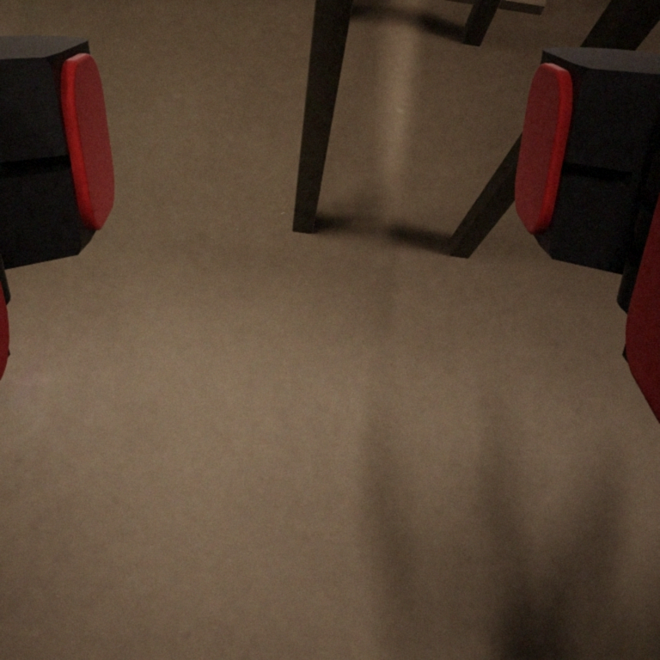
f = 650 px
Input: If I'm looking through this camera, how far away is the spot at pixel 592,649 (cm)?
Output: Close to 76.2 centimeters.
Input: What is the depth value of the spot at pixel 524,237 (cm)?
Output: It's about 90.0 centimeters away.
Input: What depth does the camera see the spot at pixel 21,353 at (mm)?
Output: Looks like 790 millimeters.
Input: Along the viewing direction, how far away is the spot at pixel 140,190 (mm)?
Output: Estimated at 863 millimeters.
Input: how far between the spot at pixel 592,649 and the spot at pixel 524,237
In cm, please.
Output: Approximately 52.1 centimeters.
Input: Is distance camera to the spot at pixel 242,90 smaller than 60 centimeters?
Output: No
